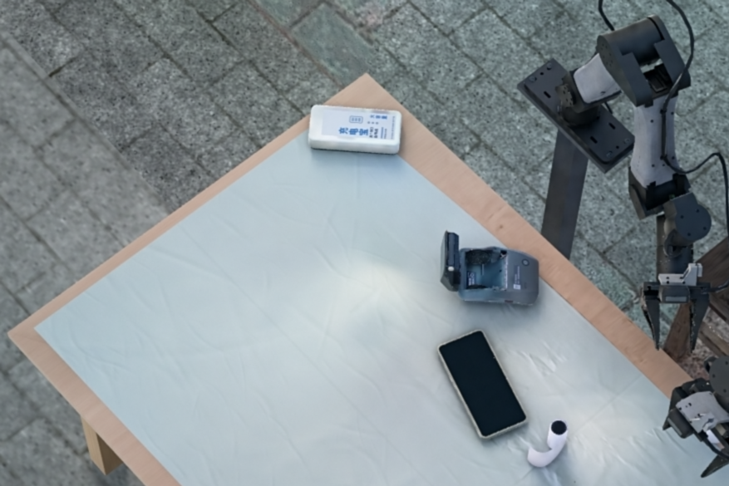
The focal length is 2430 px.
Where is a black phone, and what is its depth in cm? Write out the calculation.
Pixel: (465, 366)
Edge pixels: (458, 396), (505, 373)
Span in pixels = sqrt((505 - 458)^2 + (396 - 373)^2) = 52 px
Physical span ≈ 8.1 cm
Distance from the camera = focal length * physical span / span in pixels = 2430 * 8.1 / 52 = 378.5 cm
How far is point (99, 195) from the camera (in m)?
4.434
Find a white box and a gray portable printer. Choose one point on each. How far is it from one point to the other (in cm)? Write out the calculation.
White box: pixel (385, 135), depth ≈ 388.1 cm
Gray portable printer: pixel (515, 271), depth ≈ 376.4 cm
Difference in the image plane ≈ 29.7 cm
Depth difference = 388.1 - 376.4 = 11.7 cm
Total distance = sqrt(difference in the image plane^2 + depth difference^2) = sqrt(29.7^2 + 11.7^2) = 31.9 cm
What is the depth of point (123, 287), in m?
3.777
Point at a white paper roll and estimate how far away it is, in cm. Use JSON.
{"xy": [554, 441], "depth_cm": 364.9}
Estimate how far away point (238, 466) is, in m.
3.647
